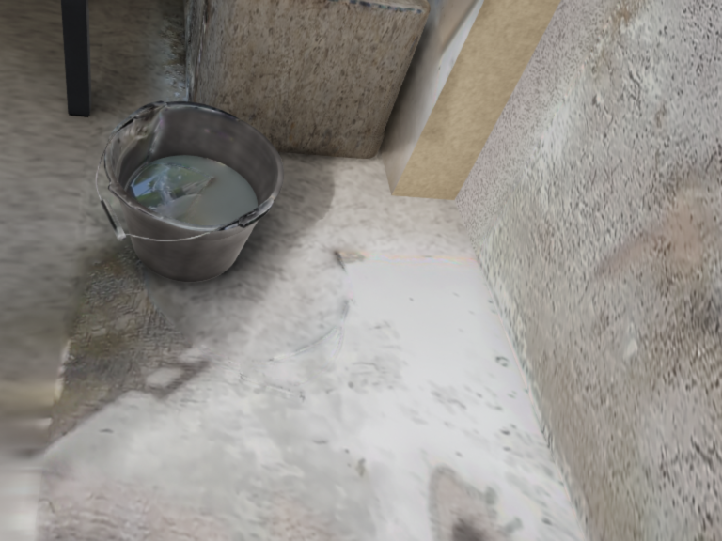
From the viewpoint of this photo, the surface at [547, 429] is 1.26 m away.
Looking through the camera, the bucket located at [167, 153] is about 1.27 m away.
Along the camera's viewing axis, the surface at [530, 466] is 1.22 m out.
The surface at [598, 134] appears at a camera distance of 1.13 m.
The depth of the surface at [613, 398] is 1.10 m.
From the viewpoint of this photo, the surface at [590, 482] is 1.15 m away.
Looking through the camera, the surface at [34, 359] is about 1.09 m away.
